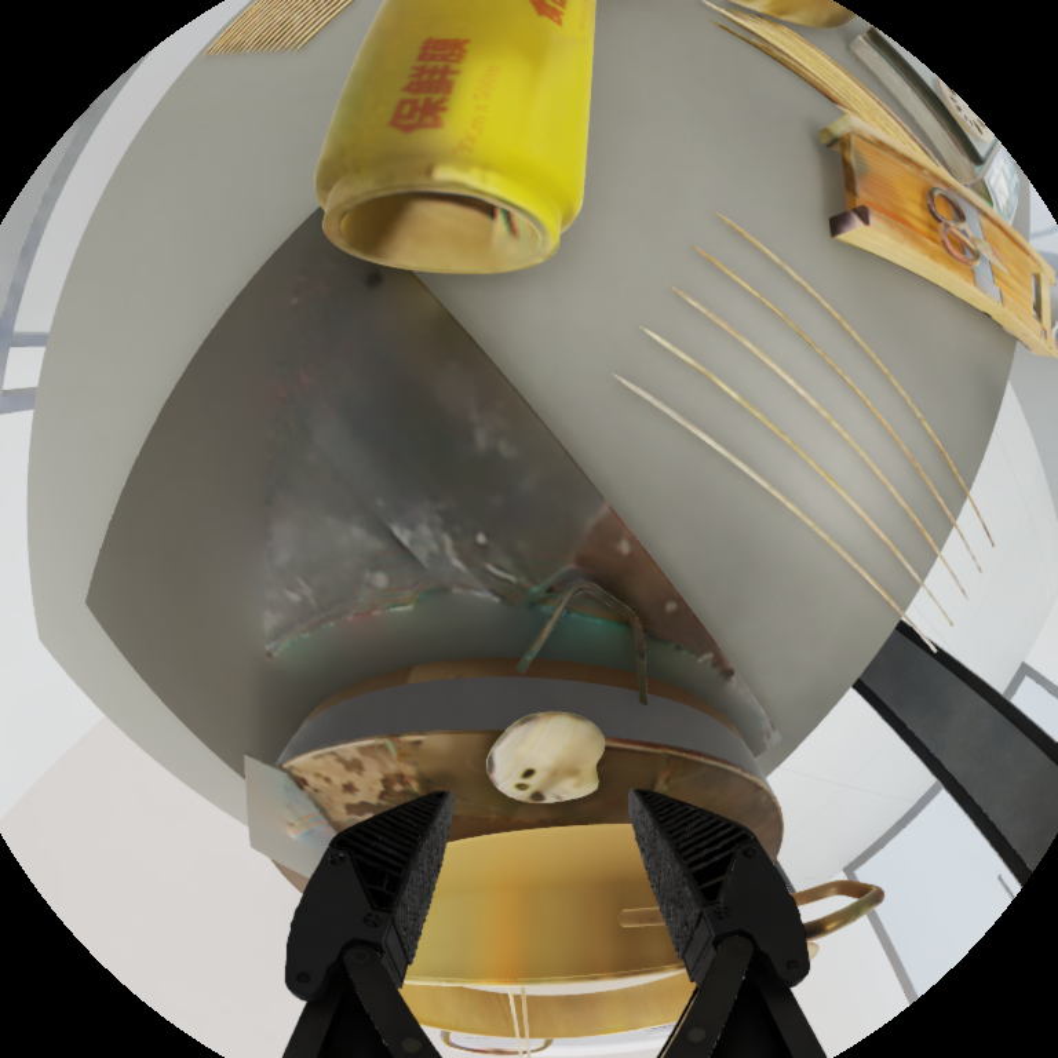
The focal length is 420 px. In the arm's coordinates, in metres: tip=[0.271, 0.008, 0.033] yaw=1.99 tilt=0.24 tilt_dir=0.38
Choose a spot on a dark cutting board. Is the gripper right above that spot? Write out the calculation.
Dark cutting board: pixel (349, 447)
Spot straight below the gripper: (540, 761)
Gap right in the image ≈ -0.094 m
Gap up in the image ≈ 0.123 m
Image right, in the arm's axes = (cos(yaw), sin(yaw)) = (cos(1.99), sin(1.99)) = (-0.407, 0.913)
Image up, in the arm's axes = (-sin(yaw), cos(yaw)) = (-0.913, -0.407)
Move = gap right × image right + gap up × image up = -0.094 × (-0.407, 0.913) + 0.123 × (-0.913, -0.407) = (-0.074, -0.136) m
New position = tip + move = (0.271, 0.008) + (-0.074, -0.136) = (0.197, -0.128) m
Distance to move = √((-0.074)² + (-0.136)²) = 0.155 m
Lined up (within 0.02 m)? 0.155 ≥ 0.02, so no
